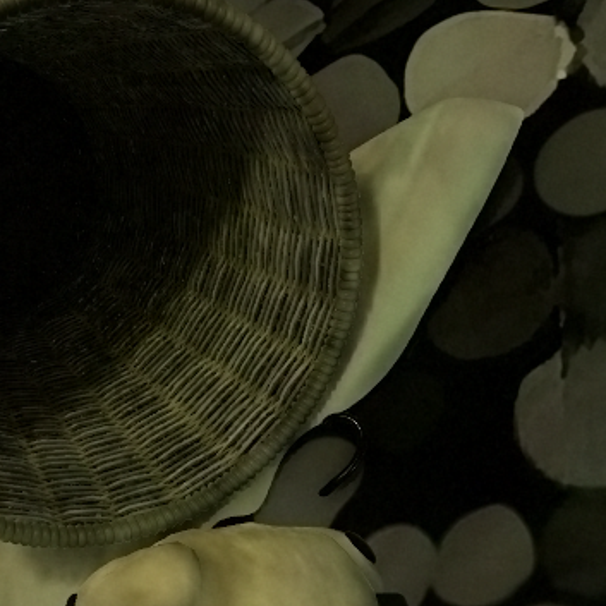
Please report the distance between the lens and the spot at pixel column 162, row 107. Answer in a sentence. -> I'd estimate 23.6 in.
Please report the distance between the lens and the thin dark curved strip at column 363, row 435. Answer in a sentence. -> I'd estimate 20.9 in.
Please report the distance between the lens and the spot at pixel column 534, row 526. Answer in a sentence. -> I'd estimate 18.4 in.
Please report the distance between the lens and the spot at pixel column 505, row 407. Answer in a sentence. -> I'd estimate 20.0 in.
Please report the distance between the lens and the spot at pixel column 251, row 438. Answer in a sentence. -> I'd estimate 21.1 in.
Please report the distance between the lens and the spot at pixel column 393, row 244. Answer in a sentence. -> I'd estimate 21.8 in.
